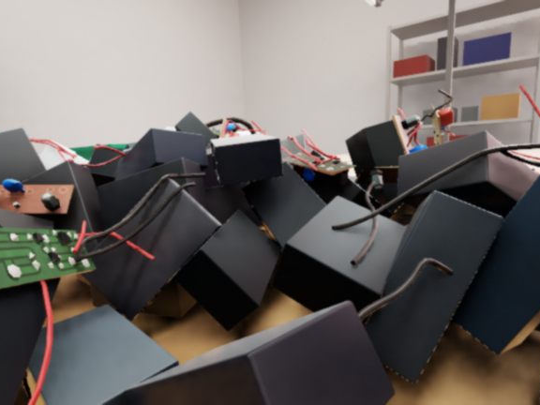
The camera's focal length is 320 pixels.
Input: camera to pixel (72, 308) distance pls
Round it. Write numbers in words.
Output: fourteen centimetres
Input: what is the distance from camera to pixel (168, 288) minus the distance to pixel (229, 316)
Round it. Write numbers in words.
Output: two centimetres
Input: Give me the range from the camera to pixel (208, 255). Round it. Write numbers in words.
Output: eleven centimetres
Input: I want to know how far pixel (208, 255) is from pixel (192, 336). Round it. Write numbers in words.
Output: four centimetres
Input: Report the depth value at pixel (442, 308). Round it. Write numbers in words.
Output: eight centimetres
